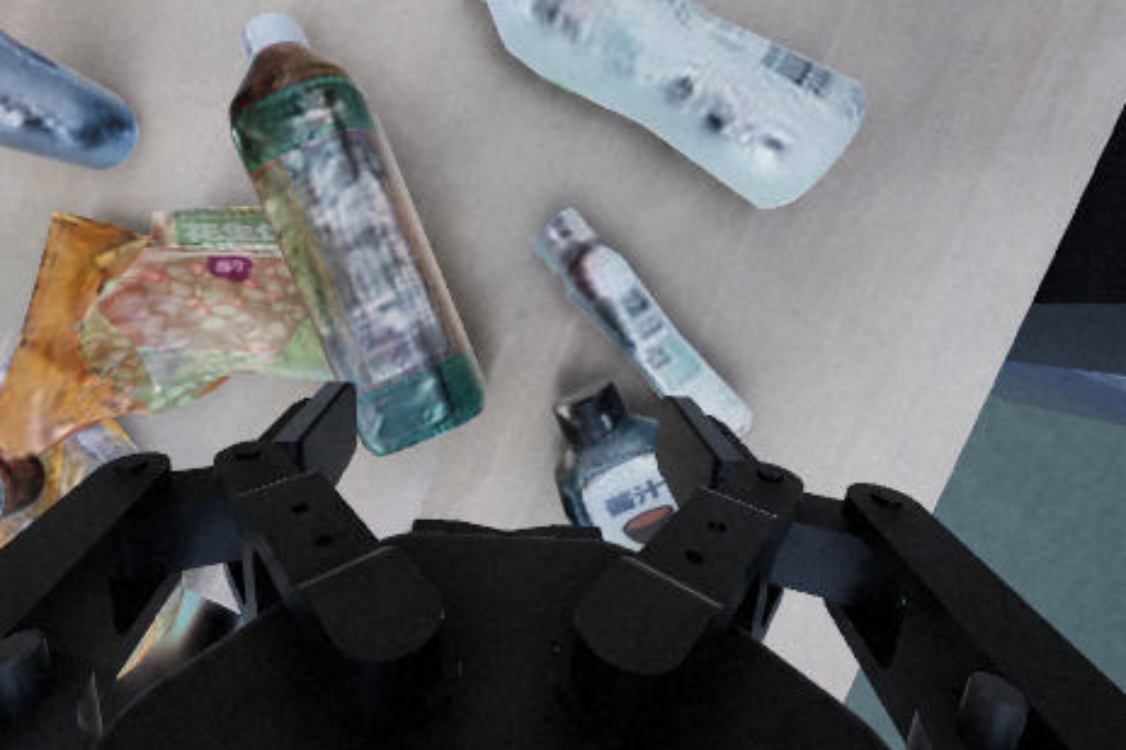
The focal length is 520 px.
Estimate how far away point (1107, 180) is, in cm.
33.4
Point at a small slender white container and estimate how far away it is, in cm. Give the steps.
Location: (617, 302)
Edge pixels: (621, 350), (662, 312)
Size in pixels = sqrt((662 - 621)^2 + (350 - 312)^2) = 56 px
True size: about 2.8 cm
Depth = focal length * true size / size in pixels = 520 * 2.8 / 56 = 26.0 cm
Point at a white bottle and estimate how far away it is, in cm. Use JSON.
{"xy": [765, 134], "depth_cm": 22.1}
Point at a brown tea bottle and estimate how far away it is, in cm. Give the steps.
Location: (282, 141)
Edge pixels: (270, 46), (436, 436)
Size in pixels = sqrt((436 - 270)^2 + (436 - 46)^2) = 424 px
True size: about 19.0 cm
Depth = focal length * true size / size in pixels = 520 * 19.0 / 424 = 23.3 cm
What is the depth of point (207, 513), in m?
0.095
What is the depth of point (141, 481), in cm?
9.0
